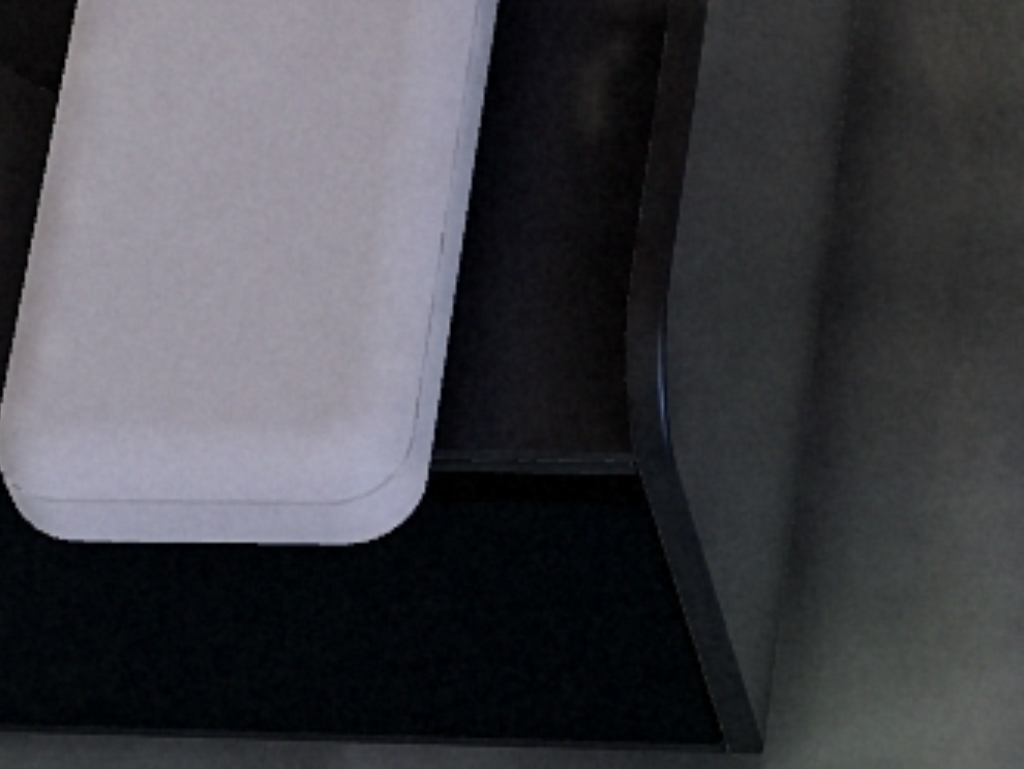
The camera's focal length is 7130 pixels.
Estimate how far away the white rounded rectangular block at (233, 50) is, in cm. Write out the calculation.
Real size ≈ 5.0 cm
Edge pixels: (71, 26), (483, 87)
Size in the image = √((483 - 71)² + (87 - 26)²) = 416 px
Distance from the camera = focal length × real size / size in the image = 7130 × 5.0 / 416 = 85.7 cm
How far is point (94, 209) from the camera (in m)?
0.837
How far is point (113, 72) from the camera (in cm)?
84.9
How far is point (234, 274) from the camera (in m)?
0.827
